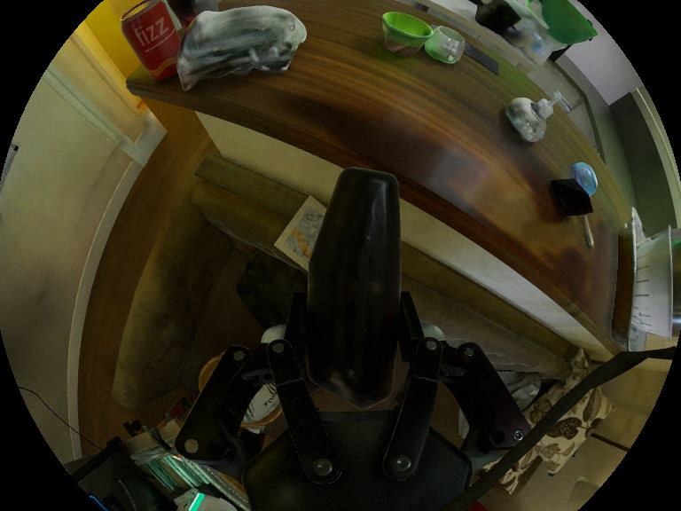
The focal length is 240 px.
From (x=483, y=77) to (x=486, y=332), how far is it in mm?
618

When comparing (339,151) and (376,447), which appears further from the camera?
(339,151)

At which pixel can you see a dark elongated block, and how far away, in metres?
(369,329), 0.116 metres

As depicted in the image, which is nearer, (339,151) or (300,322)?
(300,322)

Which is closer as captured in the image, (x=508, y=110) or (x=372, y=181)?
(x=372, y=181)

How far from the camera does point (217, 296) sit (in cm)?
77.5

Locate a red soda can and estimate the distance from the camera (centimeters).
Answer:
[161, 55], 16.9 centimeters

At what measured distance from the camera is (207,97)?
21.5cm

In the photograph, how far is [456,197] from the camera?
23.1 cm

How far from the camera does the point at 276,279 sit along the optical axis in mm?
726

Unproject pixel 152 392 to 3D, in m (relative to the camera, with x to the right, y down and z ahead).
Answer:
(-0.632, 0.459, 0.535)

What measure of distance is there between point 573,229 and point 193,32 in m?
0.58

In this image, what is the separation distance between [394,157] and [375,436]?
0.23m

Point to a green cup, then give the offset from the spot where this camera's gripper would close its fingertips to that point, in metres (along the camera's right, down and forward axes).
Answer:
(402, 39), offset (0.075, -0.317, 0.072)

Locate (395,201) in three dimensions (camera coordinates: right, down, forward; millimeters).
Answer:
(31, -30, 130)

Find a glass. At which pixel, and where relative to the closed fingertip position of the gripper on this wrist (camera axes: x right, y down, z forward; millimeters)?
(442,51), offset (144, -329, 91)

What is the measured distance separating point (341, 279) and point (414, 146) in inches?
7.49

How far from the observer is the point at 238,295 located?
0.78 m

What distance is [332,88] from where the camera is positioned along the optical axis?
0.762 ft

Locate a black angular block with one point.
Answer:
(572, 203)

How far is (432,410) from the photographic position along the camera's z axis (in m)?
0.07

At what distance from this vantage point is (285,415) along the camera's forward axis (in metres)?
0.07
